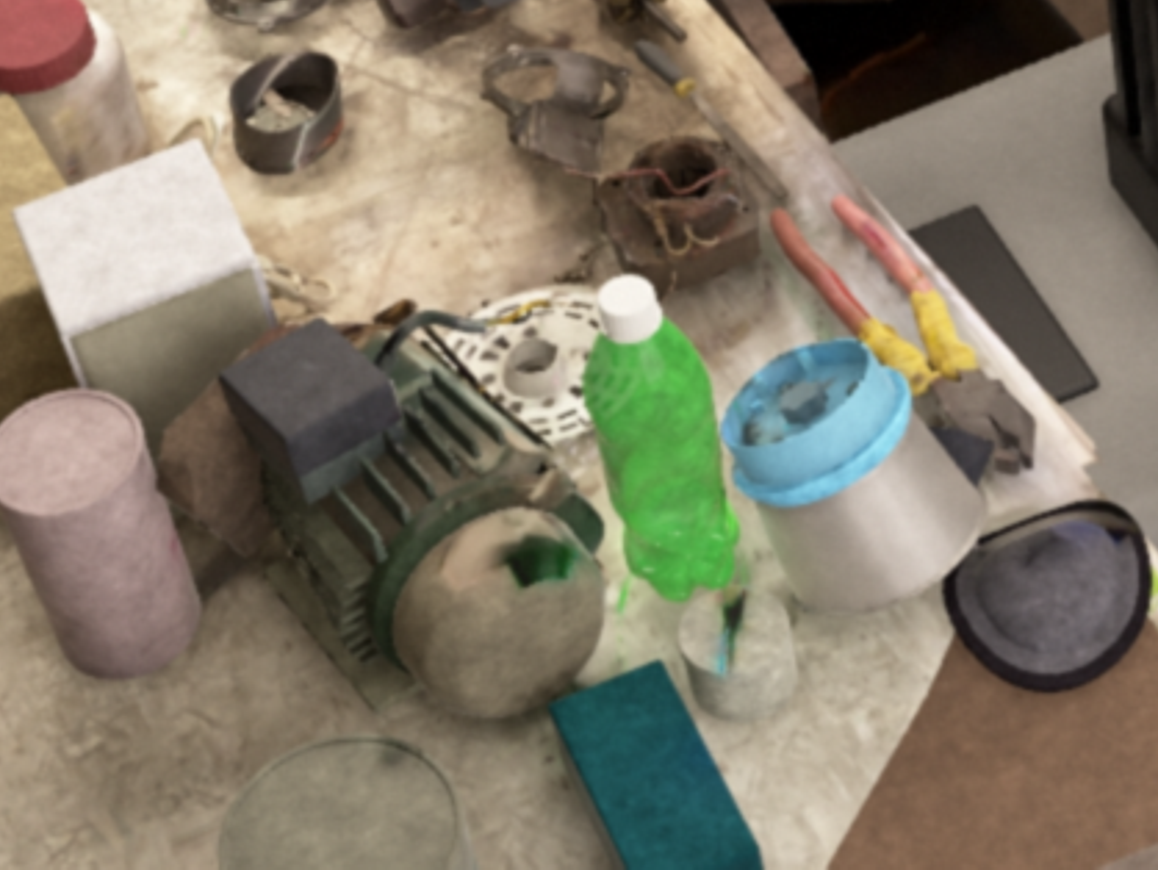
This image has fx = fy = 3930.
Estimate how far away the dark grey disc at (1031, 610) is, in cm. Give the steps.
Physical span ~ 11.2 cm
Opposite edges: (961, 639), (1152, 563)
Span in pixels = sqrt((1152 - 961)**2 + (639 - 563)**2) = 206 px
Depth = focal length * physical span / span in pixels = 3930 * 11.2 / 206 = 213.7 cm
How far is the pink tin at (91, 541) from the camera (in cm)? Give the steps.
Physical span ~ 17.0 cm
Opposite edges: (43, 396), (136, 675)
Span in pixels = sqrt((136 - 43)**2 + (675 - 396)**2) = 294 px
Depth = focal length * physical span / span in pixels = 3930 * 17.0 / 294 = 227.2 cm
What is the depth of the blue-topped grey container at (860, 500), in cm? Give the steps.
Physical span ~ 14.7 cm
Opposite edges: (806, 344), (925, 587)
Span in pixels = sqrt((925 - 806)**2 + (587 - 344)**2) = 271 px
Depth = focal length * physical span / span in pixels = 3930 * 14.7 / 271 = 213.2 cm
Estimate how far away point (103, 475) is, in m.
2.12
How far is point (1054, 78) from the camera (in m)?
2.91
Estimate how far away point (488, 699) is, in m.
2.08
